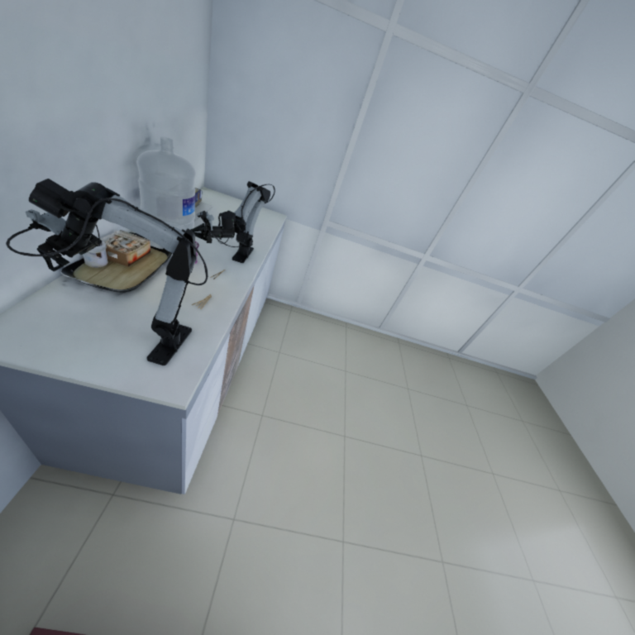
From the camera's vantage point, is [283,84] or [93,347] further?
[283,84]

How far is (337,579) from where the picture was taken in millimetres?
1381

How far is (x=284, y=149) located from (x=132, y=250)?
1349 millimetres

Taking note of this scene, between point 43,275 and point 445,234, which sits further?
point 445,234

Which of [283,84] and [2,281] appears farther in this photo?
[283,84]

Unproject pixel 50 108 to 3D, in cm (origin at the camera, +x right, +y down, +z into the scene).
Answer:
(-86.8, -68.0, 90.9)

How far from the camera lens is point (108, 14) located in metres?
1.009

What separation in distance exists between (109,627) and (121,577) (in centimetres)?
14.4

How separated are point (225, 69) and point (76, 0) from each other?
1.104m

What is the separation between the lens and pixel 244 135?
2.019m

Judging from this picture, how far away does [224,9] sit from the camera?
5.366ft

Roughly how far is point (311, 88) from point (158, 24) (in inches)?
35.39

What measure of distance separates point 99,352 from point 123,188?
86.9cm

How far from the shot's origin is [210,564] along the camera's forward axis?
1283 millimetres

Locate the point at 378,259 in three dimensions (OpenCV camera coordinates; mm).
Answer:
(549, -527, 2523)

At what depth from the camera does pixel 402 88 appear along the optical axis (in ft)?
5.844

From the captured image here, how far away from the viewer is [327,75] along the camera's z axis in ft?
5.829

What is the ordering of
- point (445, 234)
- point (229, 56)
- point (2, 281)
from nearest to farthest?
point (2, 281)
point (229, 56)
point (445, 234)

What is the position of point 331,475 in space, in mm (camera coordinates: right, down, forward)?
(90, 985, 1745)

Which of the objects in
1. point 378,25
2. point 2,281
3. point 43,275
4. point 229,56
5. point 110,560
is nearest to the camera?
point 2,281

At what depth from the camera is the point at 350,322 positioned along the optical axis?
2.954 m

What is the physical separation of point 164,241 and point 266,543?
1.494 metres

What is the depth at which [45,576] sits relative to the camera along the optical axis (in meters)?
1.114
